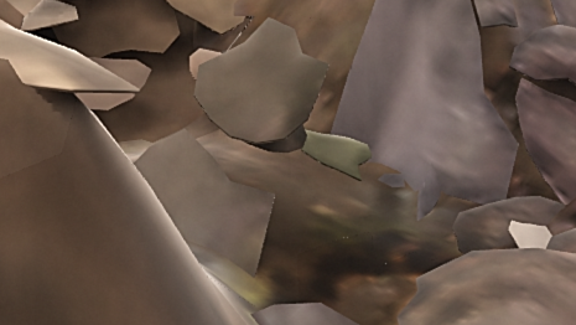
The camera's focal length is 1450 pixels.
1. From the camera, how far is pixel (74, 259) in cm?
10.9 cm
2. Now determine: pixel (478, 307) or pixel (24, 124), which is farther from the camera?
Pixel (478, 307)
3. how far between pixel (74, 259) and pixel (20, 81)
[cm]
1.9 cm
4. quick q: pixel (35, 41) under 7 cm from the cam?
No
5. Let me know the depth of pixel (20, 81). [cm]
12.0 cm
